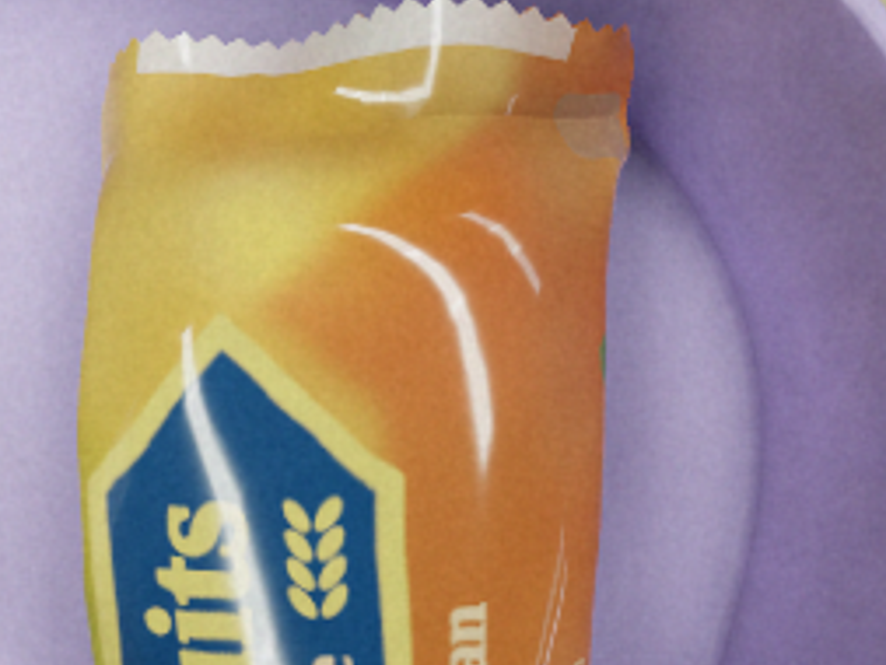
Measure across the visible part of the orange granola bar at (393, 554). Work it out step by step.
Actual size ≈ 3.8 cm
Opposite edges: (80, 535), (598, 567)
Apparent size = √((598 - 80)² + (567 - 535)²) = 519 px
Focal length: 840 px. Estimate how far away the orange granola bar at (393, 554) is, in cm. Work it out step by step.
Distance from the camera = focal length × actual size / apparent size = 840 × 3.8 / 519 = 6.2 cm
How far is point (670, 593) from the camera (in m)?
0.09
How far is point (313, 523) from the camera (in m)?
0.06
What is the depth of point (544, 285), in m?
0.06
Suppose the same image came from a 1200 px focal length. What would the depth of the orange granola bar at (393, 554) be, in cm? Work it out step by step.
Distance from the camera = focal length × actual size / apparent size = 1200 × 3.8 / 519 = 8.8 cm
